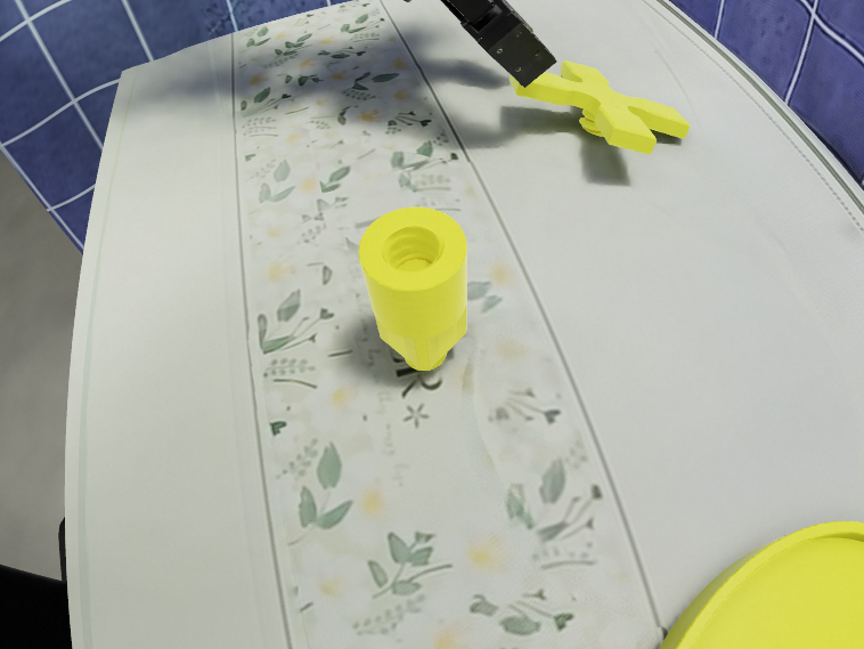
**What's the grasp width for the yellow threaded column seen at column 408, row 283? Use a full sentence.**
Edge to edge, the yellow threaded column seen at column 408, row 283 spans 4.0 centimetres.

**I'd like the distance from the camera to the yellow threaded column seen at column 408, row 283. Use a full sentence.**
The yellow threaded column seen at column 408, row 283 lies at roughly 19.5 centimetres from the camera.

